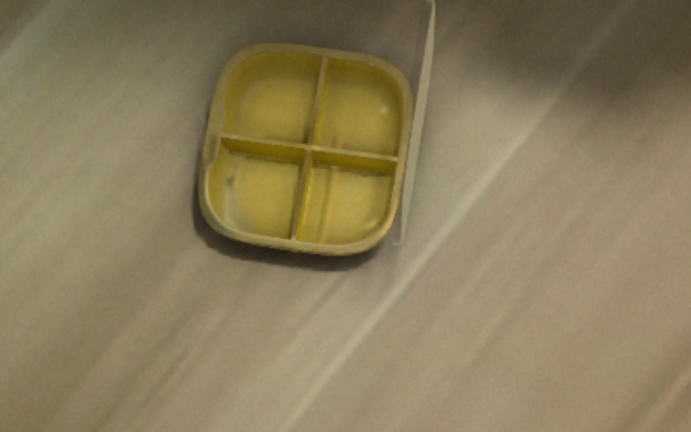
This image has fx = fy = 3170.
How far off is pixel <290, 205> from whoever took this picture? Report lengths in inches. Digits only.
43.4

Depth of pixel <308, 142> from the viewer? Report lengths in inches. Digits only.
43.2

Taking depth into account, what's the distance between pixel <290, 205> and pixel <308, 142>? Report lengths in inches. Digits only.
0.9

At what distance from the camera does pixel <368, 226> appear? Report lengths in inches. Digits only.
43.3

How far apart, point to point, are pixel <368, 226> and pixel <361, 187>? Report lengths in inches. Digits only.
0.6

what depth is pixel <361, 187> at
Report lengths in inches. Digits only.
43.5

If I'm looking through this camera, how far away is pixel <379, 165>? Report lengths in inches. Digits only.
43.3

